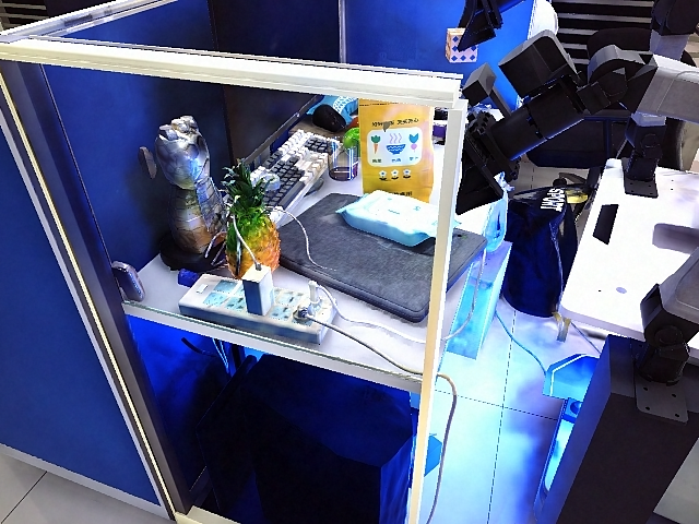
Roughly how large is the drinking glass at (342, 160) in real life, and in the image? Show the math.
True size ≈ 11.6 cm
Endpoints: (342, 136), (342, 180)
Size in pixels = 180 − 136 = 44 px
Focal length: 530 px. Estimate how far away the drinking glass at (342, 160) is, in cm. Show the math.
Distance = focal length × true size ÷ size in pixels = 530 × 11.6 ÷ 44 = 139.7 cm
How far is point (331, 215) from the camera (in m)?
1.132
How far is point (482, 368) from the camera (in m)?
1.788
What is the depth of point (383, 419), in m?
1.066
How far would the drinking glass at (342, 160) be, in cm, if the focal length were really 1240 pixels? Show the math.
Distance = focal length × true size ÷ size in pixels = 1240 × 11.6 ÷ 44 = 326.9 cm
